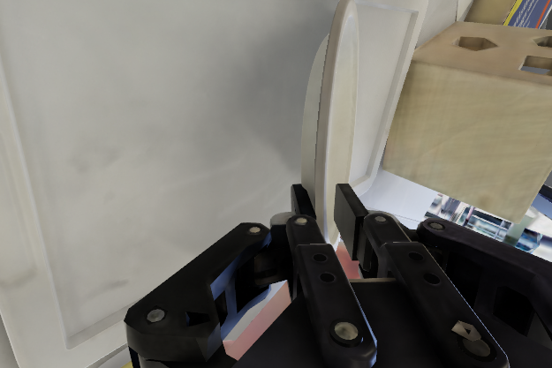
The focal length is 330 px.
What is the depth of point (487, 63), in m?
0.288
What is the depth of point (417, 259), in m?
0.093
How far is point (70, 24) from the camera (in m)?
0.108
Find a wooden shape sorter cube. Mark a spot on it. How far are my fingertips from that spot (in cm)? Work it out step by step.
Where the fingertips would meet: at (319, 200), depth ≈ 17.1 cm
Wooden shape sorter cube: at (482, 122), depth ≈ 29.4 cm
Ahead = object depth − fingertip depth = 29.4 − 17.1 = 12.3 cm
Right of the fingertips ≈ 17.0 cm
Down from the fingertips ≈ -5.9 cm
Straight-line distance = √(ahead² + right² + down²) = √(12.3² + 17.0² + (-5.9)²) = 21.8 cm
